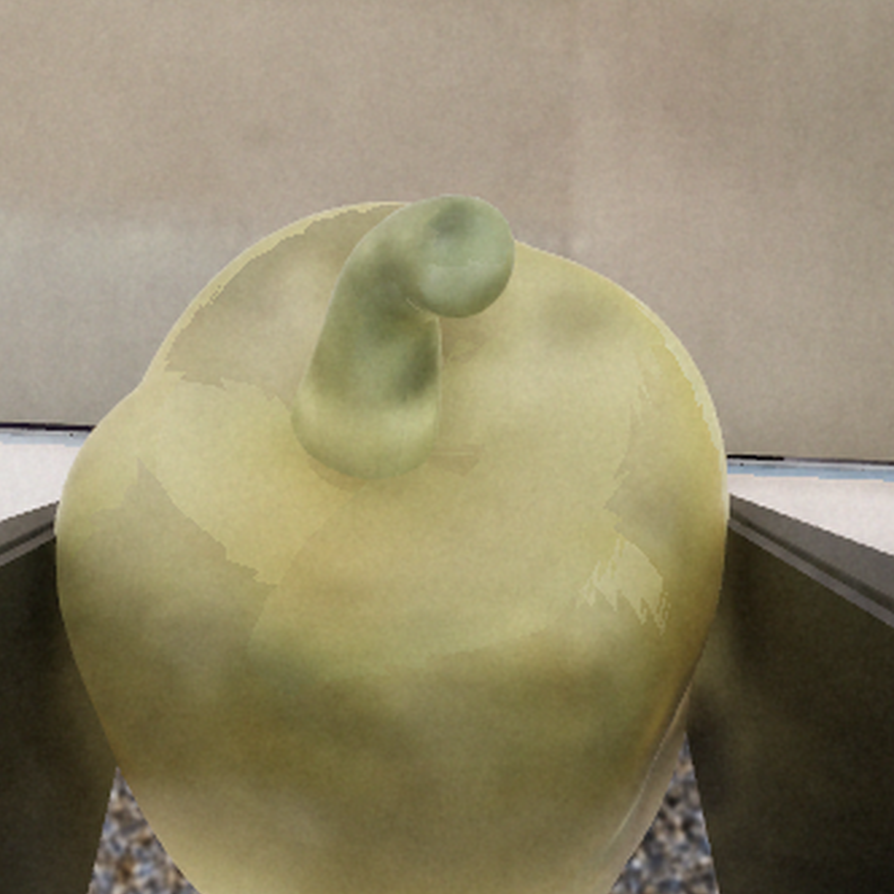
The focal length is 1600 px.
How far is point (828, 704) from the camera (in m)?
0.080
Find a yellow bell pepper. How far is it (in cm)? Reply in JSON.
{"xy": [262, 612], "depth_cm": 8.8}
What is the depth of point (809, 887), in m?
0.085
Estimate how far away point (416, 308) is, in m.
0.088
